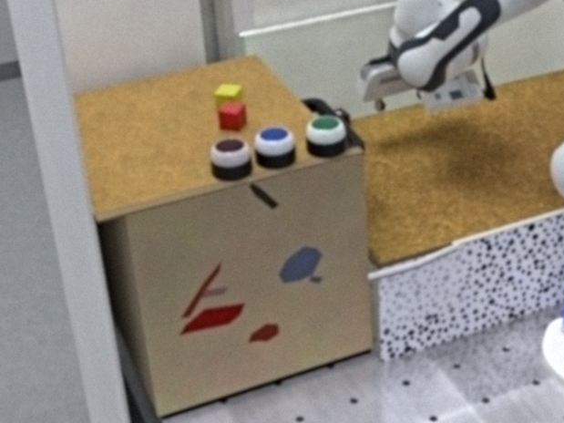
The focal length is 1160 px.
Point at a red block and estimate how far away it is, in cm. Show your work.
Pixel: (236, 112)
Edge pixels: (217, 116), (246, 116)
Size in the image = 246 - 217 = 29 px
Real size ≈ 4.8 cm
Depth = focal length * real size / size in the image = 1160 * 4.8 / 29 = 192.0 cm
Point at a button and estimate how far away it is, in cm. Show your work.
Pixel: (282, 150)
Edge pixels: (254, 151), (296, 148)
Size in the image = sqrt((296 - 254)^2 + (151 - 148)^2) = 42 px
Real size ≈ 6.4 cm
Depth = focal length * real size / size in the image = 1160 * 6.4 / 42 = 176.8 cm
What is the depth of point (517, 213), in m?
2.010
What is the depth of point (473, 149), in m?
2.212
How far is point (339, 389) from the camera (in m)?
1.932
